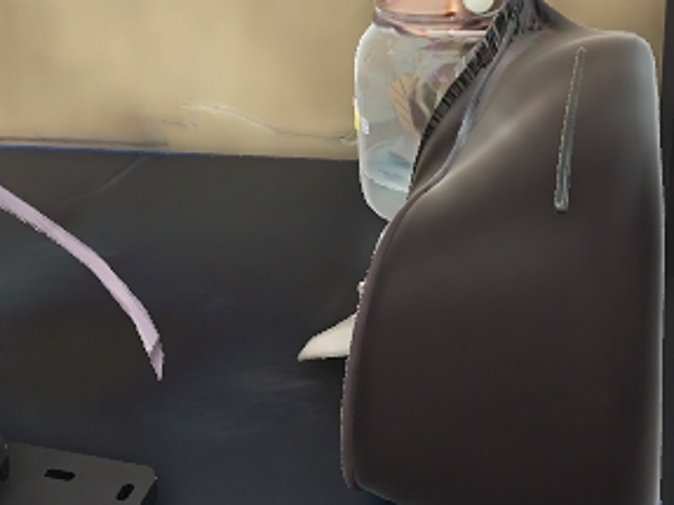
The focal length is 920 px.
The straight-line distance between the dark bag located at (503, 346) and the spot at pixel (597, 71) is 138 millimeters.
The straight-line distance between the spot at pixel (372, 339) and the spot at pixel (588, 97) is 126 millimeters.
The straight-line distance between the spot at pixel (78, 494) and the spot at pixel (231, 466) is 69 millimeters.
The straight-line distance between the spot at pixel (538, 421) and the spot at pixel (177, 109) is 523 millimeters.
Of the spot at pixel (588, 97) and the dark bag located at (503, 346), the camera is farther from the spot at pixel (588, 97).
